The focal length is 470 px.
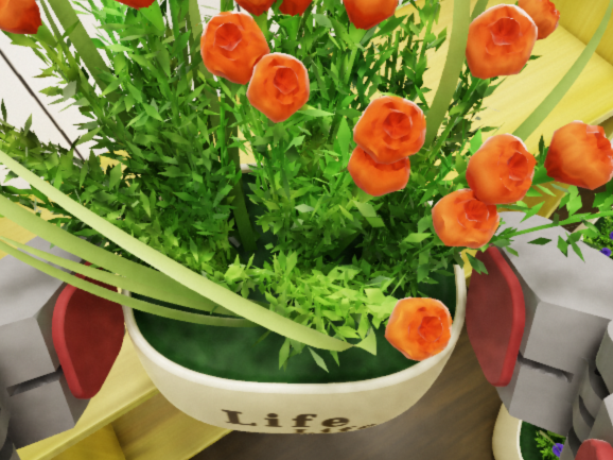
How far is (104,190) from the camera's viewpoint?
10.2cm

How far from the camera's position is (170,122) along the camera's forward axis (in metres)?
0.109

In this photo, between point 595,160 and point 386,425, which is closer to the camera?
point 595,160

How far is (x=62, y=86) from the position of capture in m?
0.243

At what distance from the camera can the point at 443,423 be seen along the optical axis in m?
0.519

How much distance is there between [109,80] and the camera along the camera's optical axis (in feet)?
0.309

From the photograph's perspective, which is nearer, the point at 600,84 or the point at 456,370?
the point at 600,84

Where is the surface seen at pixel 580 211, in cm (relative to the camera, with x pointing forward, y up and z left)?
(63.8, 2.3, -36.0)

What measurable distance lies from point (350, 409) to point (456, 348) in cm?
45.6

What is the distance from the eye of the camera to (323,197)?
0.100m

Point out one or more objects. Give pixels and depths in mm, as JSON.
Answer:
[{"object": "red flowered plant", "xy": [319, 318], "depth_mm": 89}]

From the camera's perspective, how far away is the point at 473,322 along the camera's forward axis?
0.437 ft

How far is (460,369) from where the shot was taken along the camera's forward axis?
54.6 centimetres

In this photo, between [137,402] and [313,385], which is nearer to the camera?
[313,385]

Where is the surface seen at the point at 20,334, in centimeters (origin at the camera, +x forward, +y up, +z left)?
(9.7, -2.2, 6.0)

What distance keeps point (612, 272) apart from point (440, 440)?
0.464 m

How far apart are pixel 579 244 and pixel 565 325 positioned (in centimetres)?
3.0

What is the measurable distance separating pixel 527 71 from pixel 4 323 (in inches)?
12.11
